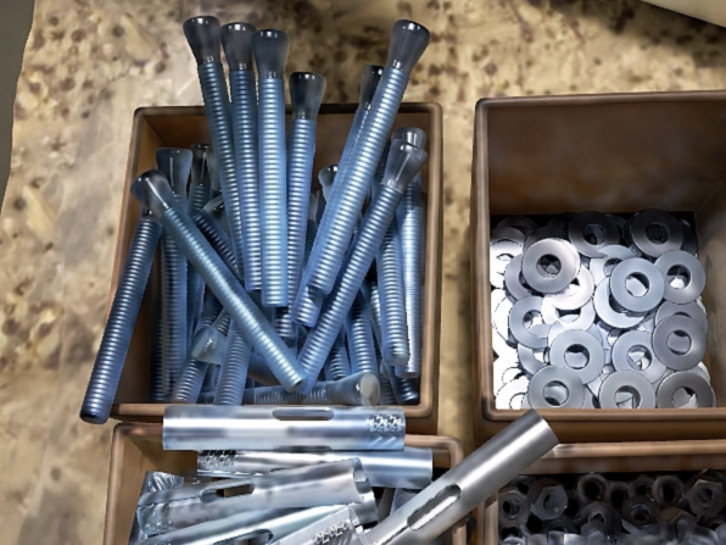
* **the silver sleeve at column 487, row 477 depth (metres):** 0.214
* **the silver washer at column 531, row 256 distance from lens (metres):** 0.335
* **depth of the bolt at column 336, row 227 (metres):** 0.234
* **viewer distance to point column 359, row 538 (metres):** 0.207
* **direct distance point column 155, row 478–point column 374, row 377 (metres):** 0.078
